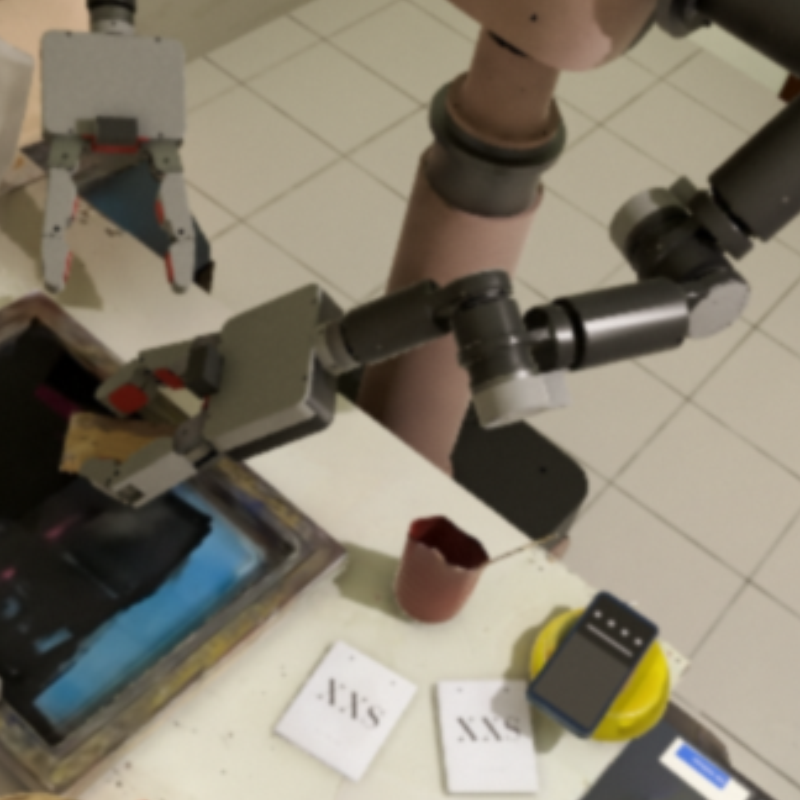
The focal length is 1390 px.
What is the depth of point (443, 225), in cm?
166.1
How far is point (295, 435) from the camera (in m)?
1.20
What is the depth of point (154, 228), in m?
1.96
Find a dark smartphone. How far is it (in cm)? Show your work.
Position in the image: (613, 650)
Edge pixels: (563, 640), (625, 683)
Size in pixels = sqrt((625 - 563)^2 + (683 - 640)^2) = 75 px
True size ≈ 7.2 cm
Distance = focal length * true size / size in pixels = 1390 * 7.2 / 75 = 133.4 cm
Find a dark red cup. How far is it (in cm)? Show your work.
Position in the image: (438, 566)
Edge pixels: (412, 617), (457, 526)
Size in pixels = sqrt((457 - 412)^2 + (617 - 526)^2) = 102 px
True size ≈ 10.4 cm
Distance = focal length * true size / size in pixels = 1390 * 10.4 / 102 = 141.7 cm
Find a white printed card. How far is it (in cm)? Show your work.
Position in the image: (354, 727)
Edge pixels: (306, 685), (385, 735)
Size in pixels = sqrt((385 - 306)^2 + (735 - 685)^2) = 93 px
True size ≈ 8.7 cm
Distance = focal length * true size / size in pixels = 1390 * 8.7 / 93 = 130.0 cm
